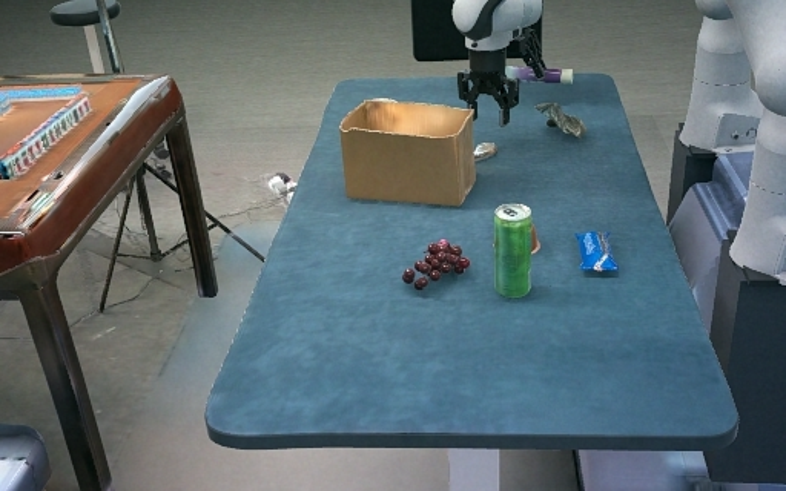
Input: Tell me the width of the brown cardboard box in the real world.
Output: 26 centimetres
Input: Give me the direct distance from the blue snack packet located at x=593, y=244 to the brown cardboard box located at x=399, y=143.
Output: 42 centimetres
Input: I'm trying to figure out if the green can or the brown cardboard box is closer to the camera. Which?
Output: The green can
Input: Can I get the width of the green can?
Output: 6 centimetres
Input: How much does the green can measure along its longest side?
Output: 15 centimetres
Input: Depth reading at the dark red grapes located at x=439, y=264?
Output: 149 centimetres
